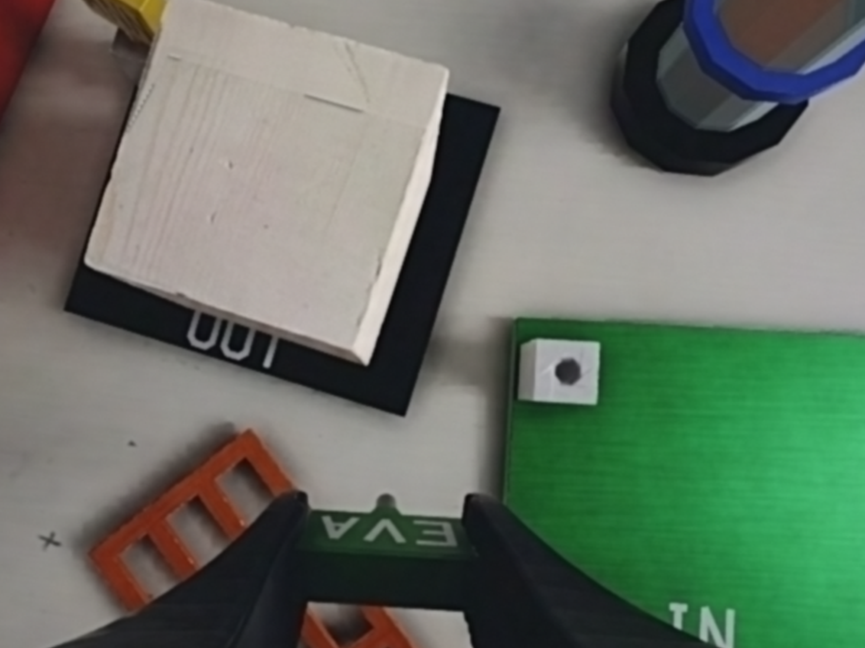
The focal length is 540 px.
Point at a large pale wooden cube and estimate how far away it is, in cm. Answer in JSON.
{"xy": [217, 152], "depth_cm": 14.7}
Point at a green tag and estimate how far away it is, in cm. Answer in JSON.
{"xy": [349, 569], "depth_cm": 10.2}
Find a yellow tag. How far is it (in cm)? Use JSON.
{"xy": [135, 12], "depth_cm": 17.7}
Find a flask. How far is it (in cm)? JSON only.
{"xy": [819, 16], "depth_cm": 14.8}
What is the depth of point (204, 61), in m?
0.147
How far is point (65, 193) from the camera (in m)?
0.239
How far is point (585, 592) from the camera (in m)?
0.077
